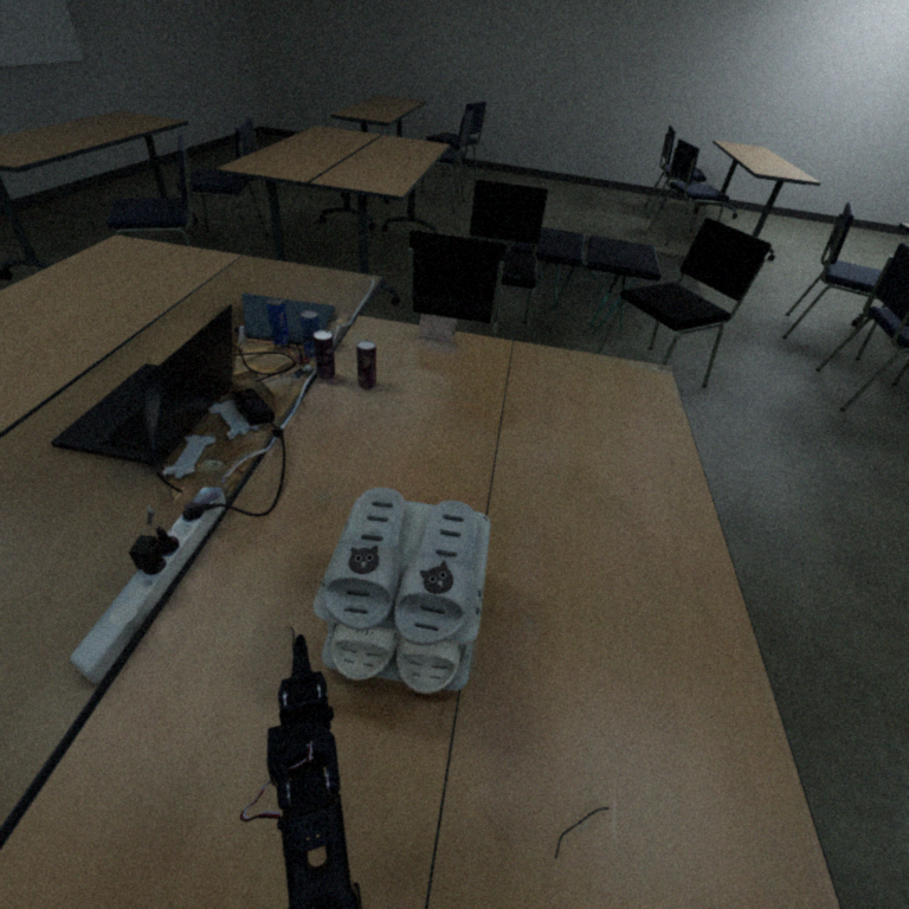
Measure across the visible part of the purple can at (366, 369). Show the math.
Actual span ≈ 13.8 cm
Opposite edges: (366, 339), (366, 389)
Span in pixels = 389 - 339 = 50 px
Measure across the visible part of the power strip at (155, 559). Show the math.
Actual span ≈ 38.1 cm
Opposite edges: (77, 668), (207, 487)
Span in pixels = √((207 - 77)² + (668 - 487)²) = 223 px
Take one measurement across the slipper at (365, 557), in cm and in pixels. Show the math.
Actual span ≈ 9.8 cm
Opposite edges: (336, 550), (398, 565)
Span in pixels = √((398 - 336)² + (565 - 550)²) = 64 px
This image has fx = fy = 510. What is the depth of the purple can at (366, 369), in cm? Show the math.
Distance from the camera = focal length · actual span / span in pixels = 510 · 13.8 / 50 = 140.8 cm
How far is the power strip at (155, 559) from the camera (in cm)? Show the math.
Distance from the camera = focal length · actual span / span in pixels = 510 · 38.1 / 223 = 87.1 cm
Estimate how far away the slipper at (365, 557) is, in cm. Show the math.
Distance from the camera = focal length · actual span / span in pixels = 510 · 9.8 / 64 = 78.1 cm
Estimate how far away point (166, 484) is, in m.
1.109
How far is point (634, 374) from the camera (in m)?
1.661
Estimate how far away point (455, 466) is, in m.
1.248
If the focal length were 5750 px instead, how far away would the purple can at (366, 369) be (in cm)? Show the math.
Distance from the camera = focal length · actual span / span in pixels = 5750 · 13.8 / 50 = 1587.0 cm
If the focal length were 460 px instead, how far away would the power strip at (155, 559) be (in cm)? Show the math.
Distance from the camera = focal length · actual span / span in pixels = 460 · 38.1 / 223 = 78.6 cm
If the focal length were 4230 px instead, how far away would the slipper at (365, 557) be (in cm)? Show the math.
Distance from the camera = focal length · actual span / span in pixels = 4230 · 9.8 / 64 = 647.7 cm
